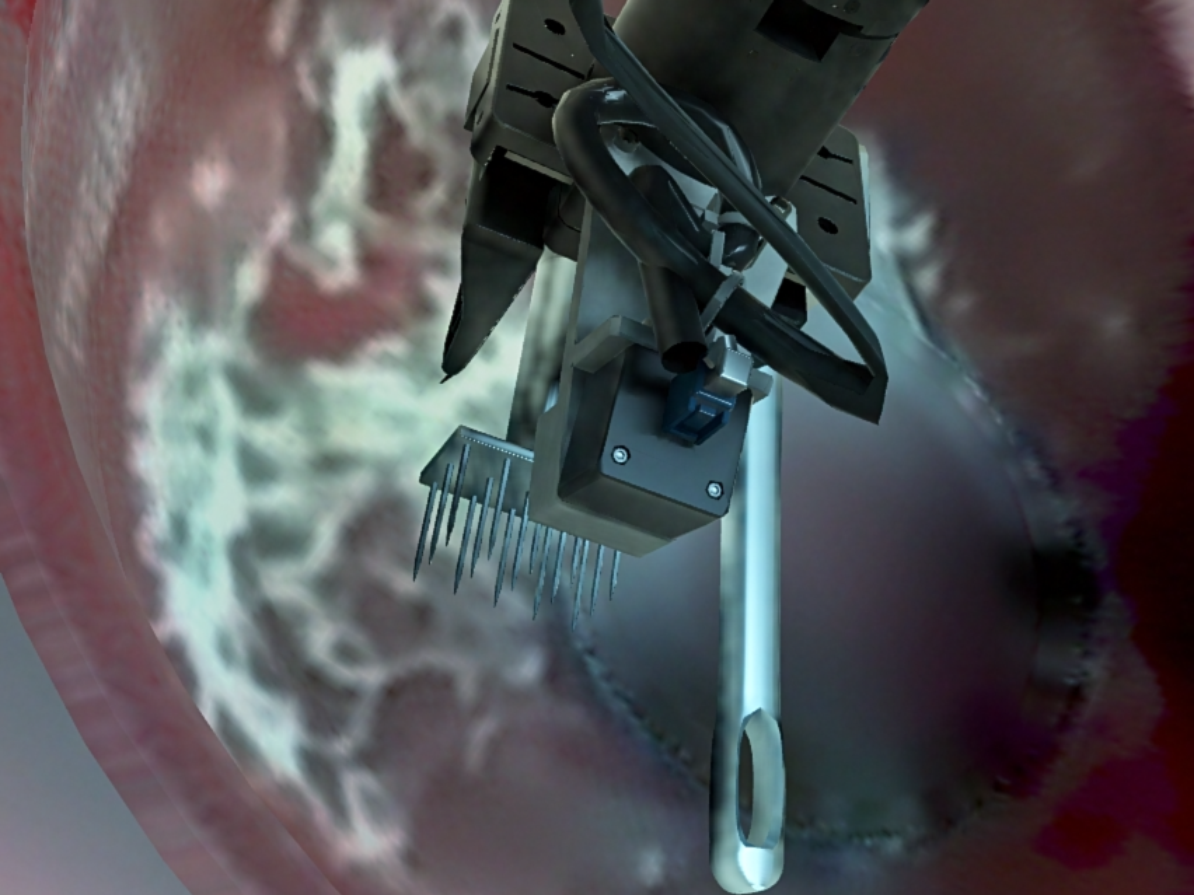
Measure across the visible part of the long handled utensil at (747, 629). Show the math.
Real size ≈ 1.7 cm
Edges: (719, 629), (780, 629)
Size in pixels = 780 - 719 = 61 px
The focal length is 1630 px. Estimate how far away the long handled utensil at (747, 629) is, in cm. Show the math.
Distance from the camera = focal length × real size / size in pixels = 1630 × 1.7 / 61 = 45.4 cm
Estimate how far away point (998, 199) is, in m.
0.564
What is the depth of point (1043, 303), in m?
0.563
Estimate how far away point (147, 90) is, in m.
0.391
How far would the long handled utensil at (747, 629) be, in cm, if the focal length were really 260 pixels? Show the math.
Distance from the camera = focal length × real size / size in pixels = 260 × 1.7 / 61 = 7.2 cm
